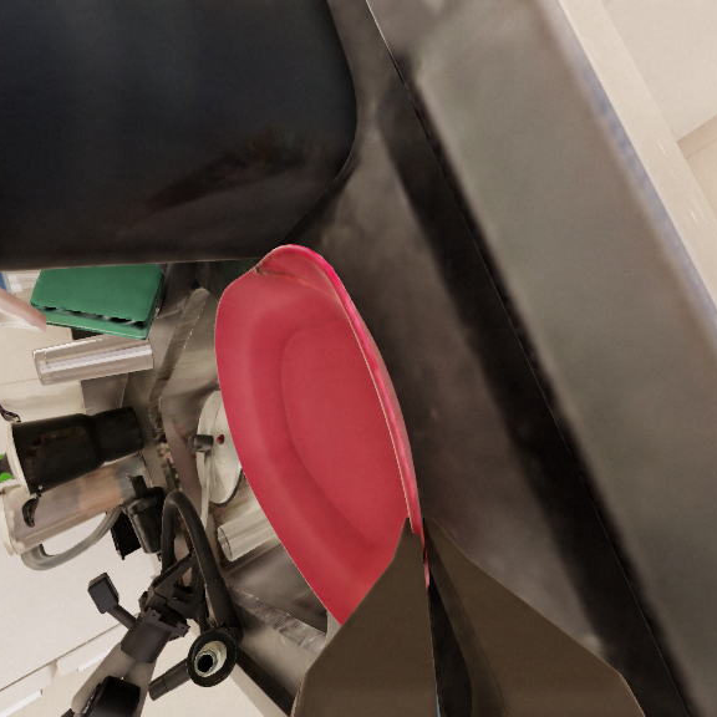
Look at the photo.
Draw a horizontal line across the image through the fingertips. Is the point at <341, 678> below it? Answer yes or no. yes
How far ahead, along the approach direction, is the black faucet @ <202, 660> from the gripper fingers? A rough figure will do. approximately 18 cm
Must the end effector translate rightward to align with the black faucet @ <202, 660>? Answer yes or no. no
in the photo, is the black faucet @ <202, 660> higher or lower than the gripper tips lower
